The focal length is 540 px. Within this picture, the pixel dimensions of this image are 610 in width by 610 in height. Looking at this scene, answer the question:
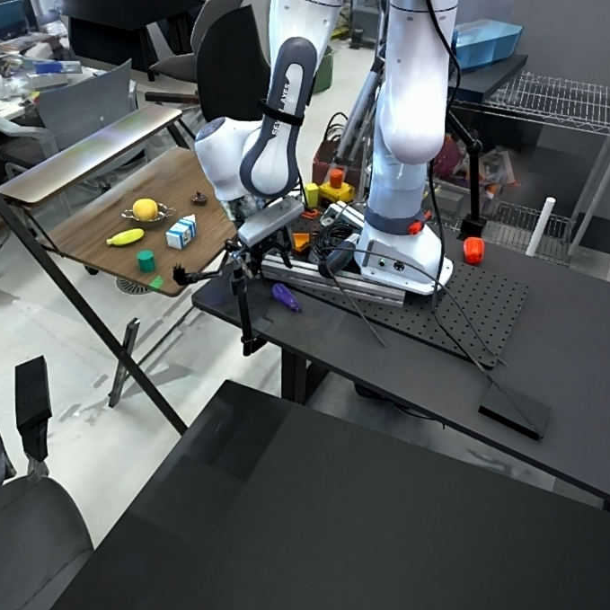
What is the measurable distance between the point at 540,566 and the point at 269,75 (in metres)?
2.54

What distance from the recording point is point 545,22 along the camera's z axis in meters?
2.20

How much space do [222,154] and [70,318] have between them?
1.49m

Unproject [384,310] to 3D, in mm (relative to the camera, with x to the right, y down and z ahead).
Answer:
(177, 12, 1208)

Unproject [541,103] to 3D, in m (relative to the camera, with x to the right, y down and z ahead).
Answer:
(1.021, -0.870, 2.382)

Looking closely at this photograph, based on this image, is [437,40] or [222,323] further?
[222,323]

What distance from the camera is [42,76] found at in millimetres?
2371

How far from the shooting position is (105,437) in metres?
1.77

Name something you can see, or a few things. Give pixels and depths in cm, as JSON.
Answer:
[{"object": "yellow stop box", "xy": [333, 187], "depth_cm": 149.9}]

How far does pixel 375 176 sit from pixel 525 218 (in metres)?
1.88

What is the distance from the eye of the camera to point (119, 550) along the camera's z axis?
0.82 m

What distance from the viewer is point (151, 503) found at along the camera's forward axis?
2.878 ft

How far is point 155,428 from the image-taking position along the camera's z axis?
71.17 inches

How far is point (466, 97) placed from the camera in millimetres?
1961

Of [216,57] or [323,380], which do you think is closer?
[323,380]

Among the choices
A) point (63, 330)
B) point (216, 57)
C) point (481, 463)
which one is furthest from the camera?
point (216, 57)

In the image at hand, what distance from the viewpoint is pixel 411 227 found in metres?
1.13

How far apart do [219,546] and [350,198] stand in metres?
1.00
